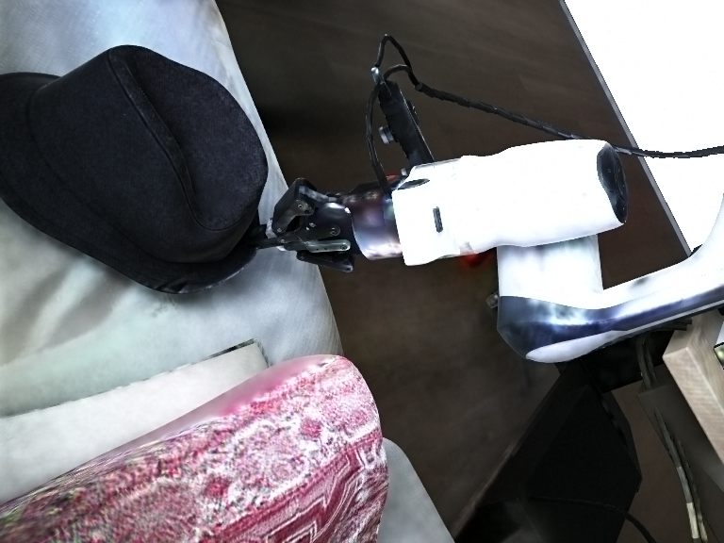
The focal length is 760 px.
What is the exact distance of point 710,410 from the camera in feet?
2.317

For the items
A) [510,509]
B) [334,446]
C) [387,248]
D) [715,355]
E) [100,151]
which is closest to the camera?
[334,446]

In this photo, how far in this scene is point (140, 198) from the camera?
0.628m

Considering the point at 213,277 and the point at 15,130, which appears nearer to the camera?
the point at 15,130

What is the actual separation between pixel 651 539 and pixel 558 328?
0.350 m

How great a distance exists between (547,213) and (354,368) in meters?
0.201

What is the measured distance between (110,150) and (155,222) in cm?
6.8

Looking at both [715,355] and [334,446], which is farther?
[715,355]

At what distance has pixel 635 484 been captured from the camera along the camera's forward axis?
1639mm

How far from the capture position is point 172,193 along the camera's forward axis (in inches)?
25.01

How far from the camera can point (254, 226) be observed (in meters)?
0.761

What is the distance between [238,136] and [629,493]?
1279 mm

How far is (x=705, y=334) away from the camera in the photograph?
757 millimetres

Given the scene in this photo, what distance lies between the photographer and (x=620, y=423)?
6.243 feet

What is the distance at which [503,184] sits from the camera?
627mm

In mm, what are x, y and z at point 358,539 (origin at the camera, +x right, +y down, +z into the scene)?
(-3, 210, 591)

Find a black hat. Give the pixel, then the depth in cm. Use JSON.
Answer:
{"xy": [174, 195], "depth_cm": 63.7}

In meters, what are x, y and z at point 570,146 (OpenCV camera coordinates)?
(0.172, -0.103, 0.622)
